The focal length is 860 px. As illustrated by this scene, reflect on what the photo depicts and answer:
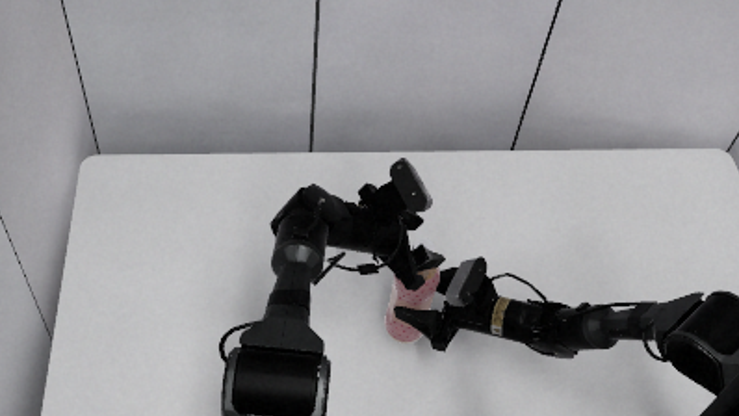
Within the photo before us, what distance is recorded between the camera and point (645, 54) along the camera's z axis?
4.948ft

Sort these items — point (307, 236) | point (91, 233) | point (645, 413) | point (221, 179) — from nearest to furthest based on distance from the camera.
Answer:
point (307, 236)
point (645, 413)
point (91, 233)
point (221, 179)

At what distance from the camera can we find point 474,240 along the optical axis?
1473mm

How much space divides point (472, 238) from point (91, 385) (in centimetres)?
65.3

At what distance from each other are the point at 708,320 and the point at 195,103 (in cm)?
95.8

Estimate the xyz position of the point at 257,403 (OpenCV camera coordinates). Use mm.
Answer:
(-102, 178, 788)

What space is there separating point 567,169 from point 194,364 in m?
0.76

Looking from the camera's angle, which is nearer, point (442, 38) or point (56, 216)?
point (56, 216)

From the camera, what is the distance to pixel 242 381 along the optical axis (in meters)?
0.79

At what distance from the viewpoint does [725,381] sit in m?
0.93

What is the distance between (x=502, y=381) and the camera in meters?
1.32

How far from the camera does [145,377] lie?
126.9 cm

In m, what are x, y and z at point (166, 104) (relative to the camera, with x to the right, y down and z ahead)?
(-0.366, -0.186, 1.544)

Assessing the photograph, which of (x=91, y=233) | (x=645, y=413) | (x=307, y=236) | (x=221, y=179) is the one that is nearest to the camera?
(x=307, y=236)

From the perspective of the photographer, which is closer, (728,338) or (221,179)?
(728,338)

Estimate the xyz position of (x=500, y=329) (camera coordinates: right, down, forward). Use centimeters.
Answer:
(18.0, 16.8, 120.0)

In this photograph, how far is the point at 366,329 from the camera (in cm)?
135.1

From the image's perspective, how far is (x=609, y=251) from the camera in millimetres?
1484

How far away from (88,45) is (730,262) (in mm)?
1146

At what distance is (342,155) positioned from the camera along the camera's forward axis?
1.56m

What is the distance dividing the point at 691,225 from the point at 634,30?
0.36m

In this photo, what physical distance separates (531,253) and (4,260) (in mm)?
826
